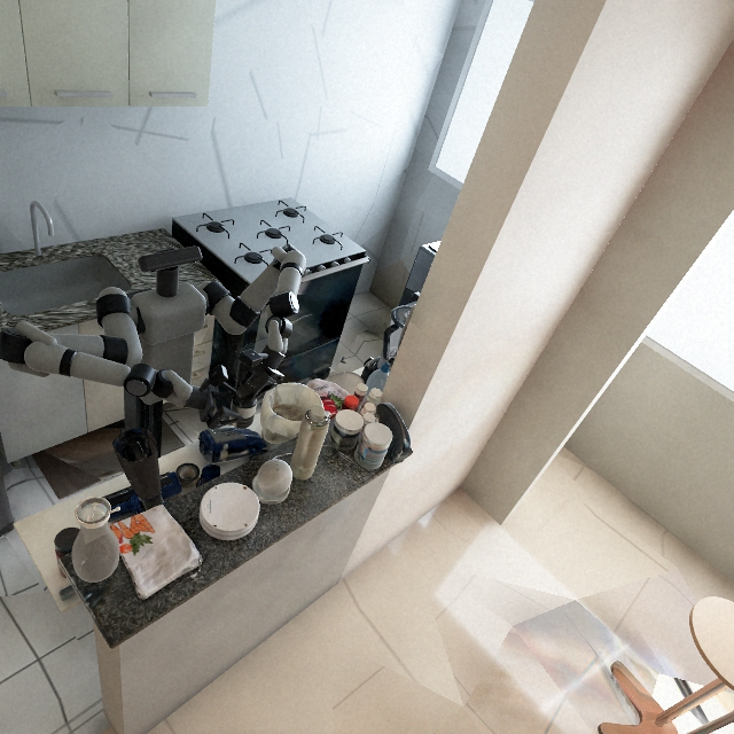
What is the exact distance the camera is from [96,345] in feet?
4.655

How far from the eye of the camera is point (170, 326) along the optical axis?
1.604 metres

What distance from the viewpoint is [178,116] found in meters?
2.450

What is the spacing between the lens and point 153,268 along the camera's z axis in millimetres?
1483

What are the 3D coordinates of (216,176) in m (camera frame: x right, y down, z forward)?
(-0.762, -0.965, 2.782)

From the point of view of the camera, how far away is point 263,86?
2.653 meters

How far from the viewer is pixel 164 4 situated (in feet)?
6.024

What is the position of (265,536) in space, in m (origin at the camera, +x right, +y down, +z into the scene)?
(-0.274, 0.457, 1.486)

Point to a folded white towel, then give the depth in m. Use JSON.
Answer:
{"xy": [150, 540], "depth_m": 1.374}

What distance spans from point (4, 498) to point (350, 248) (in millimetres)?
1916

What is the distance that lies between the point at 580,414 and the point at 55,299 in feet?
7.813

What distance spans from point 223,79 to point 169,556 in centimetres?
210.6

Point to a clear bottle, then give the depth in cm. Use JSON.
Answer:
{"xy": [101, 547], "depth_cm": 120.6}

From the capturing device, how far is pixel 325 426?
4.948 ft

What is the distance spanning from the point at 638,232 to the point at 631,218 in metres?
0.058

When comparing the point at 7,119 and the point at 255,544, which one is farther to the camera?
the point at 7,119

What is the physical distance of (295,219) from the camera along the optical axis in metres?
3.005

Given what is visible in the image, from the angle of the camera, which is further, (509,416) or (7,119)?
(509,416)

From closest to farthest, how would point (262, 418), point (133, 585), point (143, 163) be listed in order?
point (133, 585) < point (262, 418) < point (143, 163)
